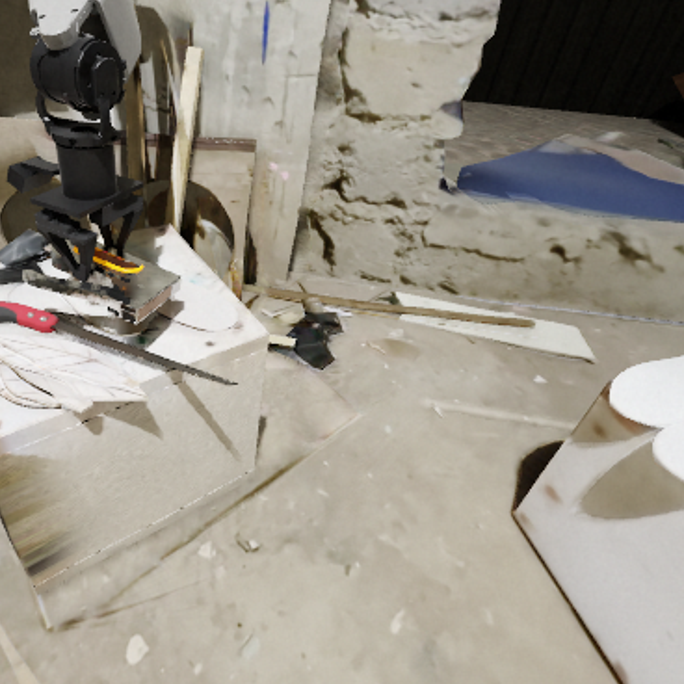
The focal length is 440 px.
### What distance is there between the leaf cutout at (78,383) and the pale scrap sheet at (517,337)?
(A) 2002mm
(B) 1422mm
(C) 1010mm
C

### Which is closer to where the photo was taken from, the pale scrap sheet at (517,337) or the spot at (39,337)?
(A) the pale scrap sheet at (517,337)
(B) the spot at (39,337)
B

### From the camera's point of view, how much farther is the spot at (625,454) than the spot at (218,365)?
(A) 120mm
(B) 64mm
A

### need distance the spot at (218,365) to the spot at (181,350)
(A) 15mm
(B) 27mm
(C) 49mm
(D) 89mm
C

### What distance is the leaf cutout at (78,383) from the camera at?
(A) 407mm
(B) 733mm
A

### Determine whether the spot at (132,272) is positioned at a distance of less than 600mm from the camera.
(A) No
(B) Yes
B

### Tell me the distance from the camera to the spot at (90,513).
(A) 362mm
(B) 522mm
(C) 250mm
B

